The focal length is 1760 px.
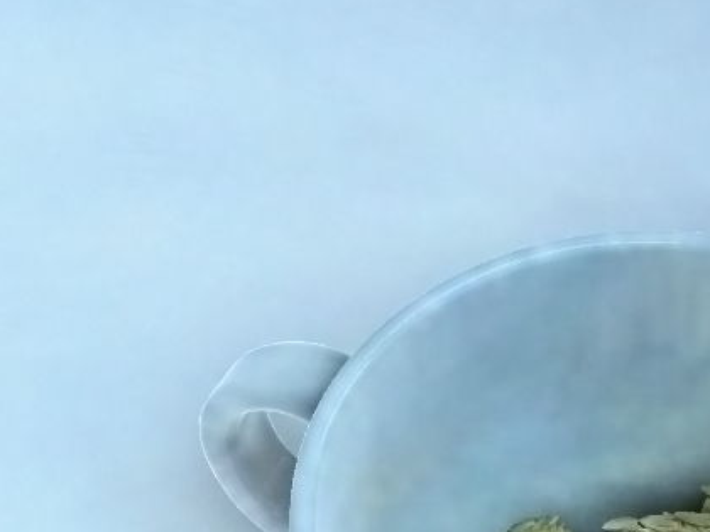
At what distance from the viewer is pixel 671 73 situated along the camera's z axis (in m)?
0.49

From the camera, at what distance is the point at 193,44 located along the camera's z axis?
20.35 inches

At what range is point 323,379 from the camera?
0.32 metres

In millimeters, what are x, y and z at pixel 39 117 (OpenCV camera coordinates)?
(-90, -43, 501)

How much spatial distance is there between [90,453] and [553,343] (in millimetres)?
129

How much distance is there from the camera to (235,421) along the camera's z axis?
336 millimetres

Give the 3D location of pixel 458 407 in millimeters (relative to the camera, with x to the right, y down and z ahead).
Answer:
(20, 27, 340)

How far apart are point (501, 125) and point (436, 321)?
0.17 m

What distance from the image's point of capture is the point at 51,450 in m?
0.42

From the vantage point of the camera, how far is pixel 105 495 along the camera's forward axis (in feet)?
1.33

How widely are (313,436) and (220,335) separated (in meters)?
0.14

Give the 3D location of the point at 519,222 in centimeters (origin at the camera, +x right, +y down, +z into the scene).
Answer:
(4.2, -1.1, 45.5)

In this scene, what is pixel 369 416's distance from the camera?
12.43 inches

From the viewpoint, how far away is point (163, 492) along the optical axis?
15.94 inches

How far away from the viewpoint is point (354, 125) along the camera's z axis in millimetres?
486

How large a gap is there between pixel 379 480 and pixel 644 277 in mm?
62
